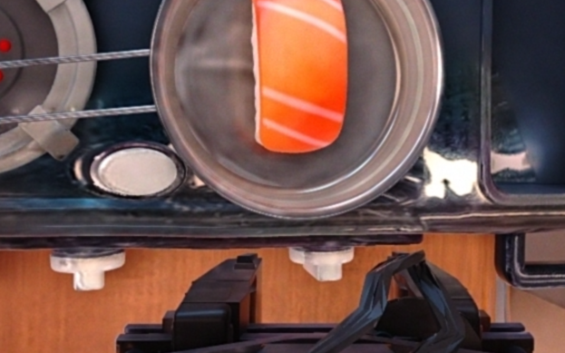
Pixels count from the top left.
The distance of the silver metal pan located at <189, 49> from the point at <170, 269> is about 3.9 inches.
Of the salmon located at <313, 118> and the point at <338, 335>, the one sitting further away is the salmon located at <313, 118>.
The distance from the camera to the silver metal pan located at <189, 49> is 8.8 inches.
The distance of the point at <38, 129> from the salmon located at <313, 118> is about 3.6 inches.
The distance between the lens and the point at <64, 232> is 9.0 inches.
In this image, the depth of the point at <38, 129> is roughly 8.6 inches.
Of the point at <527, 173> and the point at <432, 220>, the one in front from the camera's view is the point at <432, 220>.
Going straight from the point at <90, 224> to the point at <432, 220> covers 5.0 inches.
